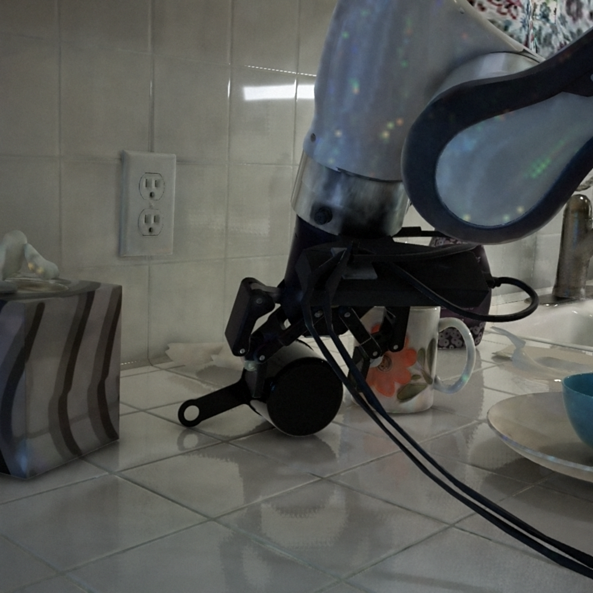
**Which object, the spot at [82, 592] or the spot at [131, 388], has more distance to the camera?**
The spot at [131, 388]

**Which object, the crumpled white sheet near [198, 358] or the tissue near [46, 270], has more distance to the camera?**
The crumpled white sheet

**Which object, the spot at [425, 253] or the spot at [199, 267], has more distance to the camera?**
The spot at [199, 267]

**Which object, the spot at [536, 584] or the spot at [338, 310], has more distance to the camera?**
The spot at [338, 310]

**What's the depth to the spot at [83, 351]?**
Approx. 25.9 inches

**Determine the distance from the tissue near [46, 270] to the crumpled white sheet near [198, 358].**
Approx. 11.7 inches

